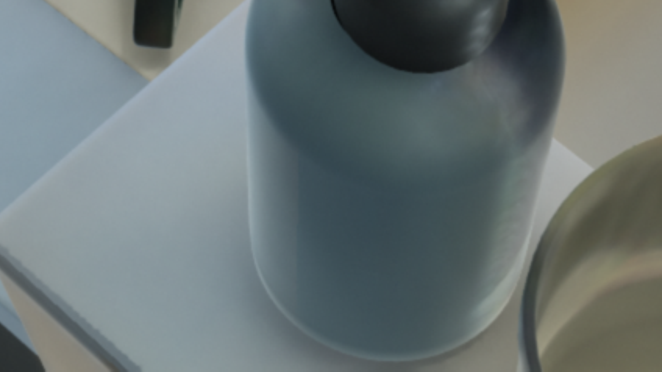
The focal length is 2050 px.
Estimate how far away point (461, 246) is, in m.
0.43
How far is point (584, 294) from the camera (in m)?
0.46
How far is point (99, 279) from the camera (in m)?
0.50
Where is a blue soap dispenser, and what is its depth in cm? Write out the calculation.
Position in the image: (431, 227)
Edge pixels: (245, 110), (544, 170)
Size in the image = sqrt((544 - 245)**2 + (170 - 110)**2) = 305 px
True size ~ 6.4 cm
Distance from the camera = focal length * true size / size in the image = 2050 * 6.4 / 305 = 43.0 cm
